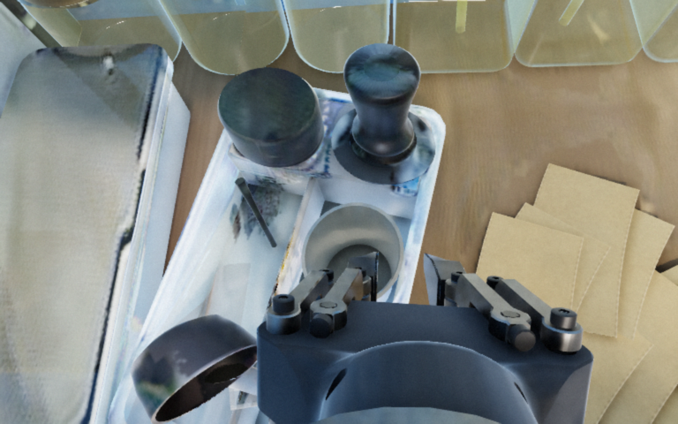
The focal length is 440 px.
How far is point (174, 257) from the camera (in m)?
0.272
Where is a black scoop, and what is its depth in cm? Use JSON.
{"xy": [230, 357], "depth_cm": 18.6}
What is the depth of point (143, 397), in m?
0.147
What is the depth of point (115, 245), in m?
0.264
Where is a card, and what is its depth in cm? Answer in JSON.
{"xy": [651, 237], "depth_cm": 29.5}
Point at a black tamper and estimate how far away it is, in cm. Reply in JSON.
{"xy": [403, 154], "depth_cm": 27.2}
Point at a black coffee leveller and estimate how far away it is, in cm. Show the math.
Pixel: (273, 104)
Edges: (259, 68), (281, 167)
Span in the image = √((281 − 259)² + (167 − 68)²) = 101 px
True span ≈ 6.5 cm
Depth = focal length × true span / span in the image = 440 × 6.5 / 101 = 28.3 cm
